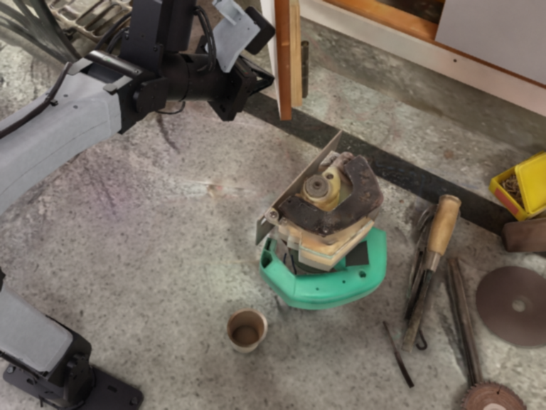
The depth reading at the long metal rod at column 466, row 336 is 80.6 centimeters.
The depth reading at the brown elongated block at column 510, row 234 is 85.9 centimeters.
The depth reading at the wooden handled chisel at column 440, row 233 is 84.8 centimeters.
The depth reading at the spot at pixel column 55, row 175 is 98.9 centimeters.
